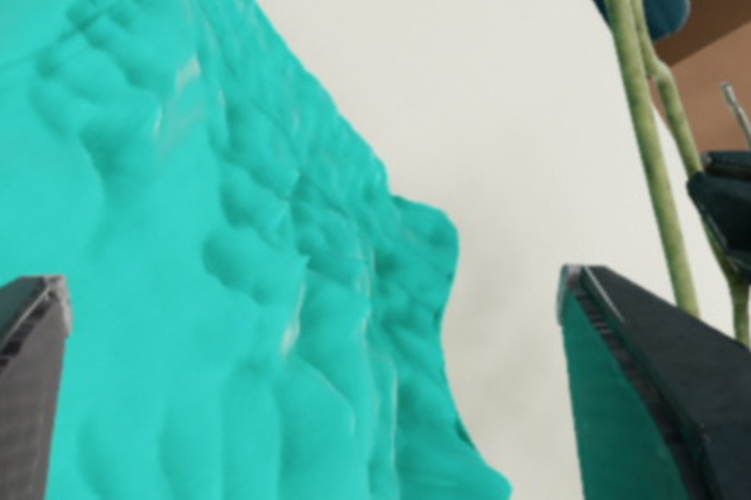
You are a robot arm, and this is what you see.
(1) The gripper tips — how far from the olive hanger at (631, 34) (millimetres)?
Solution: 125 millimeters
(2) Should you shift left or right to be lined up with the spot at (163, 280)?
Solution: left
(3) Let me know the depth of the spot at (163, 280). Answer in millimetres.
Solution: 289 millimeters
